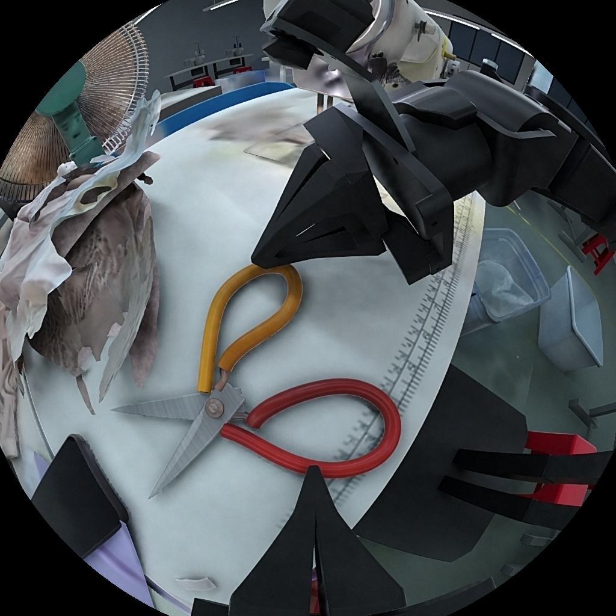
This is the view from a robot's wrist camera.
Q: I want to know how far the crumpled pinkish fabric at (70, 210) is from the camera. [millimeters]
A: 104 mm.
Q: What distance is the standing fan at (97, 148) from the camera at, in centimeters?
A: 28 cm.
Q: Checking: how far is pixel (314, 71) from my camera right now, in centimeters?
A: 15 cm.
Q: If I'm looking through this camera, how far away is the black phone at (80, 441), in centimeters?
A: 9 cm.
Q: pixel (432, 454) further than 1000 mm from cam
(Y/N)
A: N.
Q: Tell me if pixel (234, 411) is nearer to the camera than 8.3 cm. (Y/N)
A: N.
